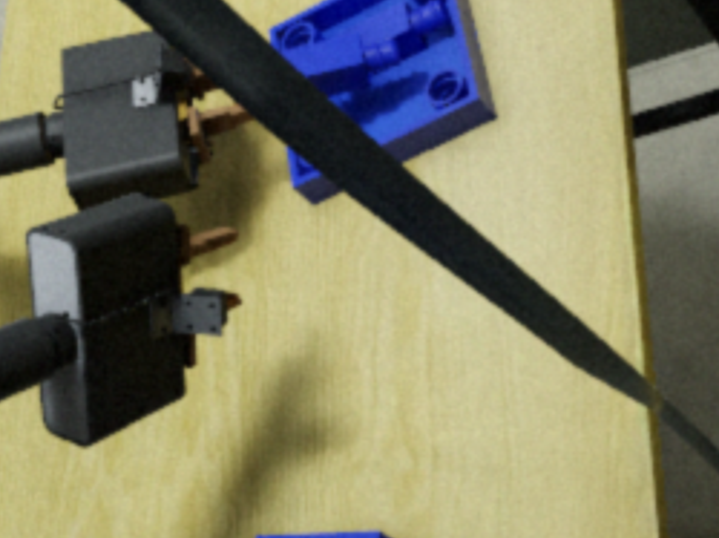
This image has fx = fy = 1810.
Depth-wise, of the spot at pixel (714, 76) and the spot at pixel (547, 263), the nearer is the spot at pixel (547, 263).
Comparing the spot at pixel (660, 81) with the spot at pixel (90, 346), the nearer to the camera is the spot at pixel (90, 346).
From the lens, the spot at pixel (102, 87) is about 1.36 m away.
Looking through the camera, the spot at pixel (33, 332) is about 1.10 m away.
The distance from the camera to the spot at pixel (257, 447) is 1.31 m.
The vector from the spot at pixel (547, 263) to the spot at pixel (33, 332) has a length of 0.36 m.
